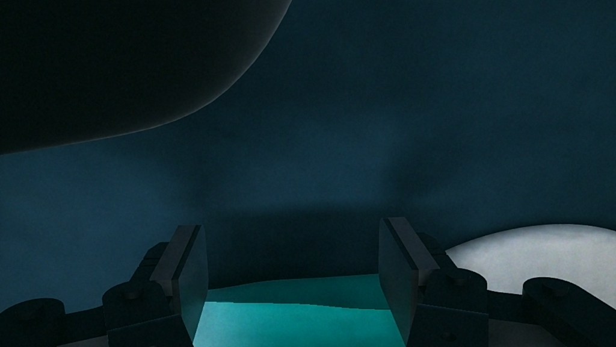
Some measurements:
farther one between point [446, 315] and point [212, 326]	Point [212, 326]
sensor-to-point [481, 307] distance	10.0 cm
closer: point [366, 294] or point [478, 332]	Point [478, 332]
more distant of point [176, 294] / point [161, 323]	Point [176, 294]
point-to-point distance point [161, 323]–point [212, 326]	6.8 cm
